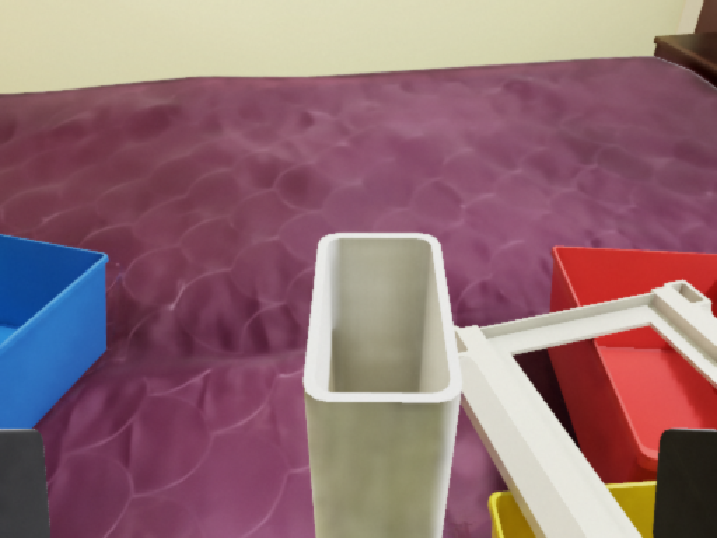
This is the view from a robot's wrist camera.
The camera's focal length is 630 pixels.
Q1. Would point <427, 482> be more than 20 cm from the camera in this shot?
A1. no

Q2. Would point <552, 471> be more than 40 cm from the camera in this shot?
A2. yes

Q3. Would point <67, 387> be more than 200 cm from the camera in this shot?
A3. no

